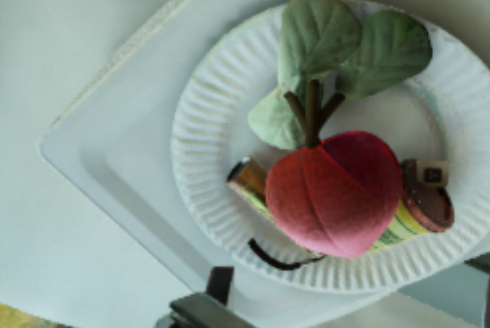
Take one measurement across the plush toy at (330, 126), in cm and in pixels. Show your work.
Physical size ≈ 12.5 cm
Edge pixels: (304, 246), (356, 16)
Apparent size = √((356 - 304)² + (246 - 16)²) = 236 px
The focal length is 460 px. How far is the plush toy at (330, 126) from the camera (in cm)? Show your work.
Distance = focal length × physical size / apparent size = 460 × 12.5 / 236 = 24.4 cm
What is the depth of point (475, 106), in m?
0.267
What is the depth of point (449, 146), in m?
0.297
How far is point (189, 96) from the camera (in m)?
0.292
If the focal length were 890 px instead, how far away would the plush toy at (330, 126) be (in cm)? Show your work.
Distance = focal length × physical size / apparent size = 890 × 12.5 / 236 = 47.1 cm
